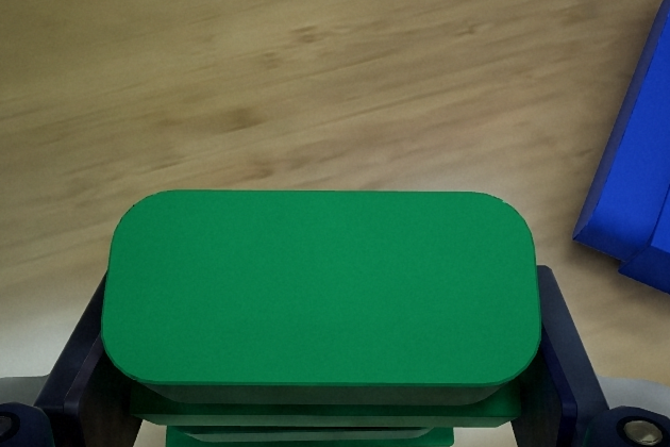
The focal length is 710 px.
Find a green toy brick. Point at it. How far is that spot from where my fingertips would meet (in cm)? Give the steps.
Where the fingertips would meet: pixel (327, 304), depth ≈ 13.3 cm
Green toy brick: pixel (388, 345), depth ≈ 9.5 cm
Forward = object depth - fingertip depth = 9.5 - 13.3 = -3.8 cm
Right of the fingertips ≈ 0.9 cm
Down from the fingertips ≈ 0.2 cm
Straight-line distance = √(forward² + right² + down²) = √((-3.8)² + 0.9² + 0.2²) = 3.9 cm
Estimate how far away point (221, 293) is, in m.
0.10
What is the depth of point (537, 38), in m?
0.30
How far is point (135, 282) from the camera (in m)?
0.10
